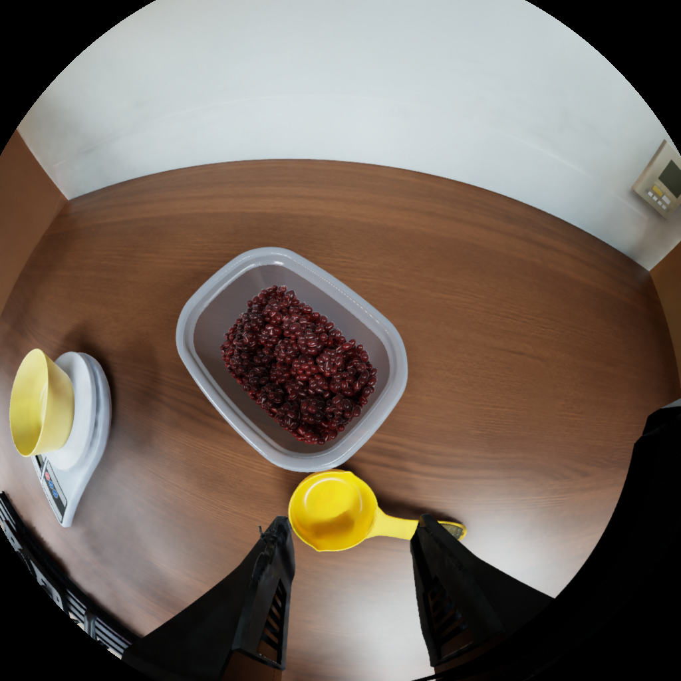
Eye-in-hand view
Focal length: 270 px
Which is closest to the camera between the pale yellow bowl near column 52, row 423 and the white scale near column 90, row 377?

The pale yellow bowl.

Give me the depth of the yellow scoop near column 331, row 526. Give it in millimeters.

About 182 millimeters.

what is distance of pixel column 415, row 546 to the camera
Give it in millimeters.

About 75 millimeters.

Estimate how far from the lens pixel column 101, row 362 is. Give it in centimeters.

About 24 centimeters.

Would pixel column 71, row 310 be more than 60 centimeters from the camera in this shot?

Nope.

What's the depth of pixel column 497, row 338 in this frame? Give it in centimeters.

About 25 centimeters.

